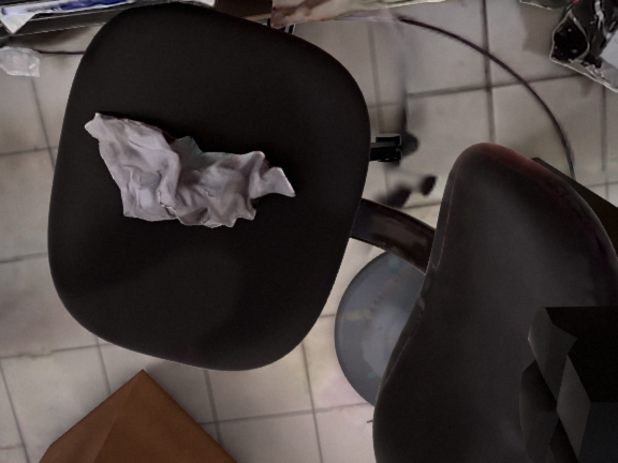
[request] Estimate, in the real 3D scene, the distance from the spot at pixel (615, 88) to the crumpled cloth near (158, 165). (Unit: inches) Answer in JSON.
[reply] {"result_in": 33.7}
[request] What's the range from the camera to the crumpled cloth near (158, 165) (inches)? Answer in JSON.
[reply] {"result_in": 34.3}
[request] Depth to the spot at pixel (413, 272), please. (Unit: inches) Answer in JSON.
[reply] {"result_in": 55.8}
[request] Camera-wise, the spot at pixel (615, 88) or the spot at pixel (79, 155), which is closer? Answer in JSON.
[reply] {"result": "spot at pixel (79, 155)"}
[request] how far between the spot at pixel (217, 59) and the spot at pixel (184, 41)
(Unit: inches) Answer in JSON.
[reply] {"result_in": 1.7}
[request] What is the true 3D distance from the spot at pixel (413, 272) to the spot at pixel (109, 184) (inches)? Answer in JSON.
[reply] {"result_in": 27.7}
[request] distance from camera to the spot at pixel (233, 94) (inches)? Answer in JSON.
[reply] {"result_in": 34.0}
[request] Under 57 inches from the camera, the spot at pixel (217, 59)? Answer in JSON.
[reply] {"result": true}
